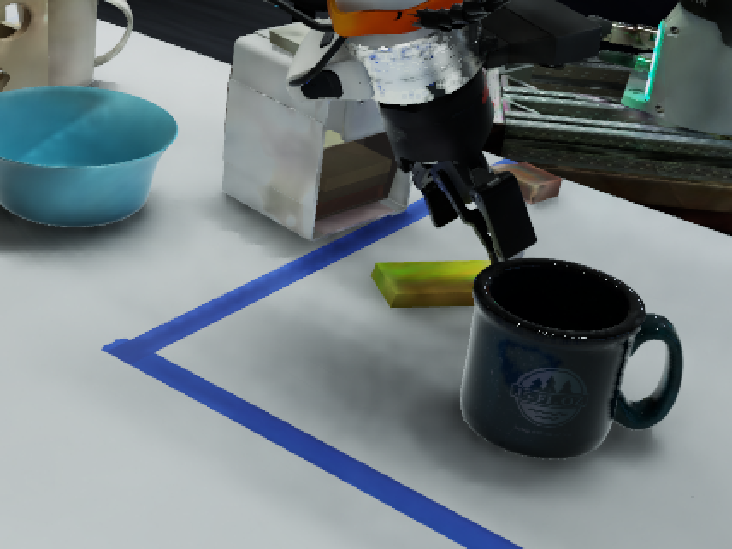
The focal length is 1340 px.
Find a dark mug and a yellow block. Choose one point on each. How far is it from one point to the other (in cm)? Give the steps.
Dark mug: pixel (537, 373), depth ≈ 80.5 cm
Yellow block: pixel (447, 274), depth ≈ 102.1 cm
Offset in the image plane ≈ 6.8 cm
Depth offset = 102.1 - 80.5 = 21.6 cm
Straight-line distance = √(offset in the image plane² + depth offset²) = √(6.8² + 21.6²) = 22.6 cm
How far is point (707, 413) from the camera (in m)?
0.89
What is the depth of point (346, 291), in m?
1.02
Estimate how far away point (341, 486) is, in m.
0.80
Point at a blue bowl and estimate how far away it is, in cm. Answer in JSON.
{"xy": [29, 147], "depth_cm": 117.2}
